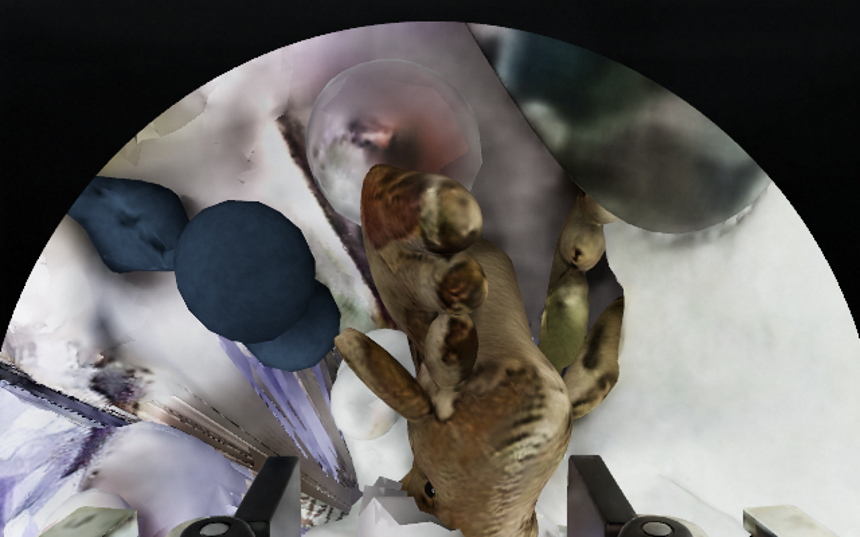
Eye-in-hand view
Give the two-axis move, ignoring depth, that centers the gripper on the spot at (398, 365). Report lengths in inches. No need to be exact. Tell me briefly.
The offset is 0 inches left and 1 inch up.
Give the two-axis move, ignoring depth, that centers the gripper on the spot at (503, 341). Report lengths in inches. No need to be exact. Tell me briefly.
The offset is 1 inch right and 1 inch up.
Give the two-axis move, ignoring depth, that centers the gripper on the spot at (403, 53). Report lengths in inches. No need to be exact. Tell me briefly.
The offset is 0 inches left and 4 inches up.
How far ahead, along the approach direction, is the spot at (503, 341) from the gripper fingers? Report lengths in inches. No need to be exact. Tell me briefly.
1 inch from the fingertips.
